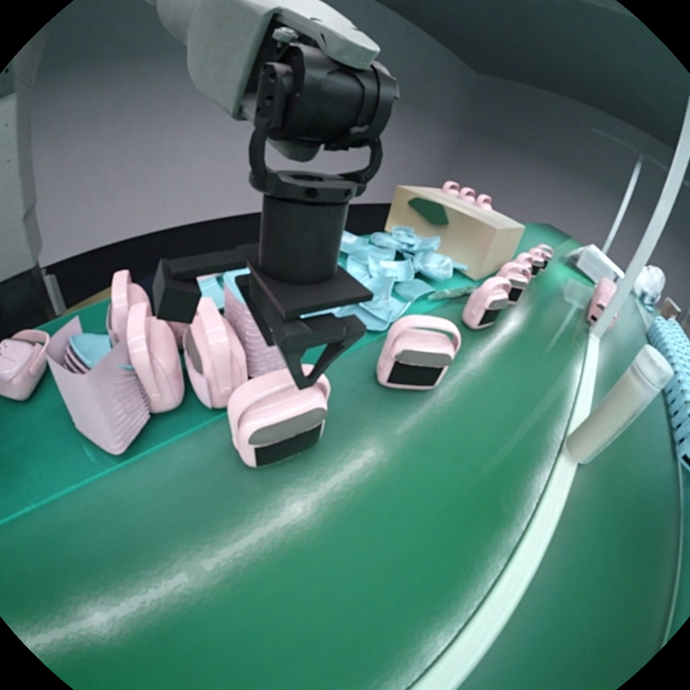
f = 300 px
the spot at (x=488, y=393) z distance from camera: 494 millimetres
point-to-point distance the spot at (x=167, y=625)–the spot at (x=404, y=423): 391 millimetres
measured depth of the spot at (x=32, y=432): 248 millimetres
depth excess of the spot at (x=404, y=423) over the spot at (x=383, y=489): 83 millimetres
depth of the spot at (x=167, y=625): 162 millimetres
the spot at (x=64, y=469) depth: 237 millimetres
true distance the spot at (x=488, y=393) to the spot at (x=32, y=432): 740 millimetres
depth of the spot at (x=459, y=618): 212 millimetres
